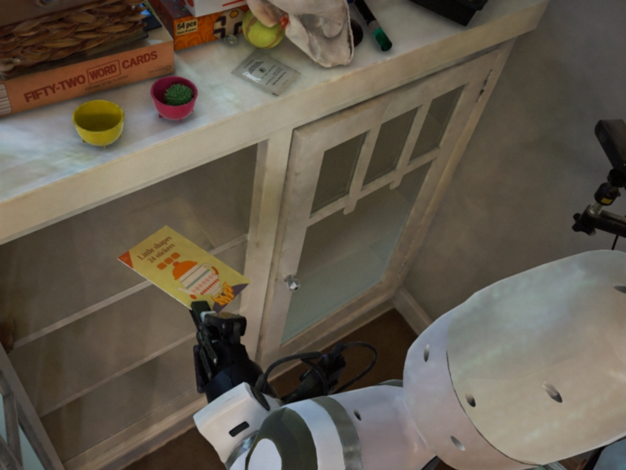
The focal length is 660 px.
What is the distance between the wipe packet @ column 274, row 78 and the yellow bowl @ column 92, row 116, measured point to point?
[A] 39.7 centimetres
[B] 61.3 centimetres
[C] 25.7 centimetres
-> C
Which one's nearer, the surface at column 454, row 128 or the yellow bowl @ column 92, row 116?
[A] the surface at column 454, row 128
[B] the yellow bowl @ column 92, row 116
-> B
Of the surface at column 515, row 298 and the wipe packet @ column 274, row 78, which sits deeper in the scene?
[A] the wipe packet @ column 274, row 78
[B] the surface at column 515, row 298
-> A
Tell me the distance between the camera and the surface at column 15, row 338.
[A] 55.4 centimetres
[B] 28.9 centimetres
[C] 106.3 centimetres
-> C
Distance of the surface at column 23, row 75 relative to the printed card @ column 167, row 250?
[A] 15.3 centimetres
[B] 27.7 centimetres
[C] 90.8 centimetres
[D] 50.2 centimetres
-> B
Which of the surface at column 259, row 185 or the printed card @ column 167, row 250 is the shorter distance from the camera?
[A] the surface at column 259, row 185
[B] the printed card @ column 167, row 250
-> B
Work out which of the surface at column 231, row 403 and the surface at column 23, row 75 is closer to the camera.
[A] the surface at column 231, row 403
[B] the surface at column 23, row 75
-> A
